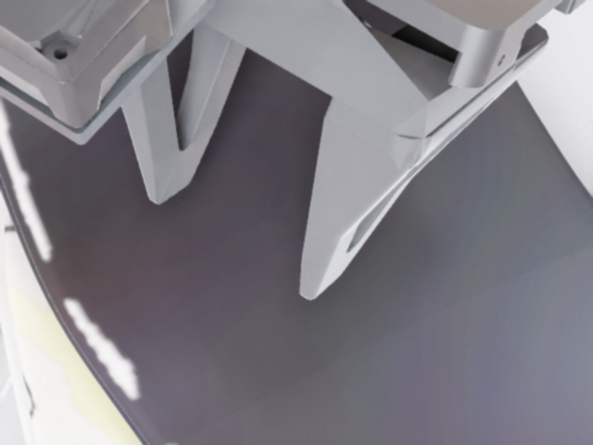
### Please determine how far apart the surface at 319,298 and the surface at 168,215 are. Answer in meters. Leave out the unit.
0.045

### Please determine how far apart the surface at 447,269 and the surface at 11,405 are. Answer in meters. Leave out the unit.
0.134

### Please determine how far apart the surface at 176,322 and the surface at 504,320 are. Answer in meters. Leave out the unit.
0.086

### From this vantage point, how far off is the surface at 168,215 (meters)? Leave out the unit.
0.368

